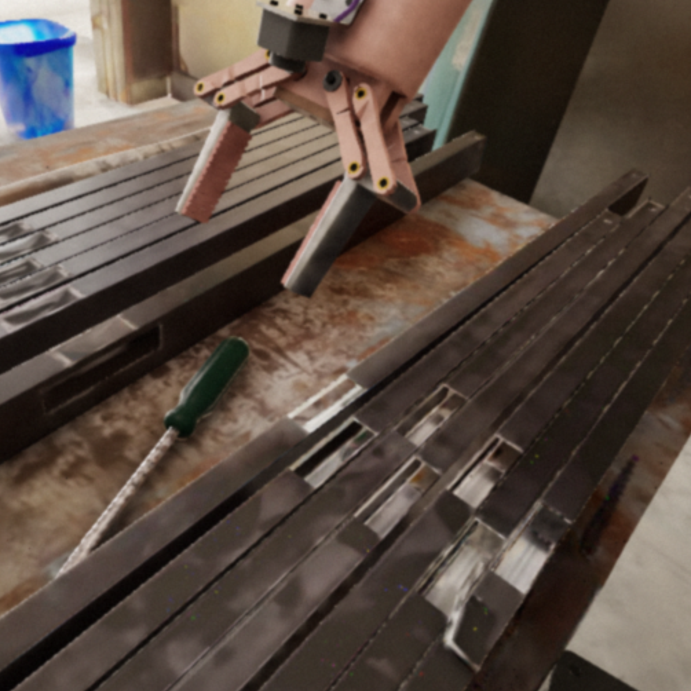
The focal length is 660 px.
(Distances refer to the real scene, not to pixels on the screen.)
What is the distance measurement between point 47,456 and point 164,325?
0.100m

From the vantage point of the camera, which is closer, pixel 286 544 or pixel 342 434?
pixel 286 544

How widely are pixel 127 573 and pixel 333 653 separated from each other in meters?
0.088

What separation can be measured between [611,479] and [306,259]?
0.231 metres

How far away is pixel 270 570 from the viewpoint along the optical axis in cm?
27.7

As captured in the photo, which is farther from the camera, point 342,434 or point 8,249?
point 8,249

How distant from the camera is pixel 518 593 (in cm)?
28.9

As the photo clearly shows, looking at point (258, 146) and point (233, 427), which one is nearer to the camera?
point (233, 427)

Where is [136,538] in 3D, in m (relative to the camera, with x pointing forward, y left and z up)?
(0.275, 0.088, -0.082)

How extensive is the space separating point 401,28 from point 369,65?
0.021 meters

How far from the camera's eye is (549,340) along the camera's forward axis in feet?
1.434

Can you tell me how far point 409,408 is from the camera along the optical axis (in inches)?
14.51

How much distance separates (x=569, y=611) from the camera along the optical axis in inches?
12.97

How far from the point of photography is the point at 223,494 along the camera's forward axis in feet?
0.984

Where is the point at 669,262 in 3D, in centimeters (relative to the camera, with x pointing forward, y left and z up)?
(54.9, -26.0, 6.7)

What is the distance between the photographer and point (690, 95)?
5.630 feet

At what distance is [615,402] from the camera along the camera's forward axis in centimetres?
40.0

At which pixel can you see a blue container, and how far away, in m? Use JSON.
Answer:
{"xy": [11, 44], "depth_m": 1.917}
